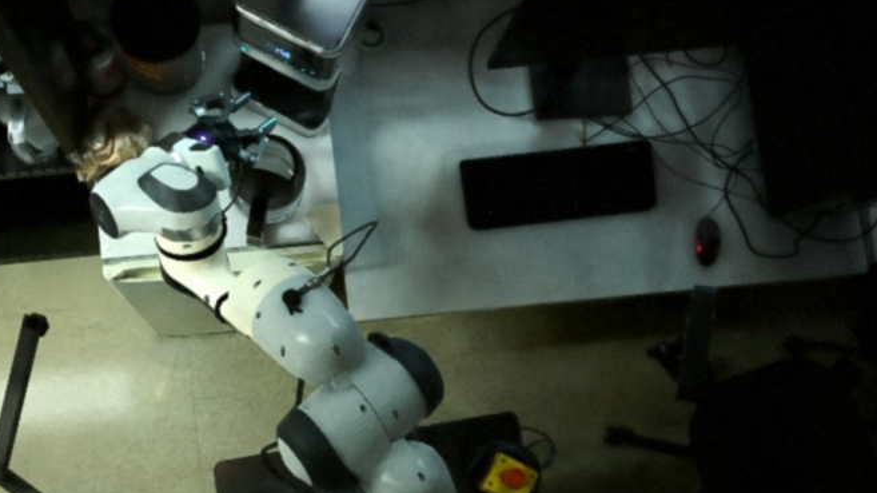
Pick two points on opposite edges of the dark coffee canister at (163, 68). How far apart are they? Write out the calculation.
Physical span ≈ 15.0 cm
Edge pixels: (128, 74), (204, 62)
Apparent span = √((204 − 128)² + (74 − 62)²) = 77 px
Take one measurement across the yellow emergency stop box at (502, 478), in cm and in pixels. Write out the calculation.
Physical span ≈ 9.7 cm
Edge pixels: (484, 468), (529, 492)
Apparent span = √((529 − 484)² + (492 − 468)²) = 51 px
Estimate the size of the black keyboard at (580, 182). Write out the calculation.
Physical span ≈ 44.9 cm
Edge pixels: (463, 196), (653, 174)
Apparent span = √((653 − 463)² + (196 − 174)²) = 191 px
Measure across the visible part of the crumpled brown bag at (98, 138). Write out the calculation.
Physical span ≈ 16.1 cm
Edge pixels: (66, 157), (138, 117)
Apparent span = √((138 − 66)² + (157 − 117)²) = 82 px
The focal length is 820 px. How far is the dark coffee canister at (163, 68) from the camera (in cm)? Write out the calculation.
Depth = focal length × physical span / apparent span = 820 × 15.0 / 77 = 159.7 cm
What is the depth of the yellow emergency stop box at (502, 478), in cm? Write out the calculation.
Depth = focal length × physical span / apparent span = 820 × 9.7 / 51 = 156.0 cm
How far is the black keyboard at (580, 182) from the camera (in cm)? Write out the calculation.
Depth = focal length × physical span / apparent span = 820 × 44.9 / 191 = 192.8 cm
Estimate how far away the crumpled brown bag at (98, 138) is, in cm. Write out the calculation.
Depth = focal length × physical span / apparent span = 820 × 16.1 / 82 = 161.0 cm
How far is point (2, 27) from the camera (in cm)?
110.6
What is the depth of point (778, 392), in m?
2.130
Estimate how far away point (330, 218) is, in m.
1.666
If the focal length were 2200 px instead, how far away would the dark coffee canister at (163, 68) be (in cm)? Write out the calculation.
Depth = focal length × physical span / apparent span = 2200 × 15.0 / 77 = 428.6 cm
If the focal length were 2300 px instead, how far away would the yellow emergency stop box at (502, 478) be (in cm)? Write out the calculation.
Depth = focal length × physical span / apparent span = 2300 × 9.7 / 51 = 437.5 cm
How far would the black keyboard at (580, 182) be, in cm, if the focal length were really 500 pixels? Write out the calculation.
Depth = focal length × physical span / apparent span = 500 × 44.9 / 191 = 117.5 cm
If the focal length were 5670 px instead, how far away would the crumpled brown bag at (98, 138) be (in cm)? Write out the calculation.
Depth = focal length × physical span / apparent span = 5670 × 16.1 / 82 = 1113.3 cm
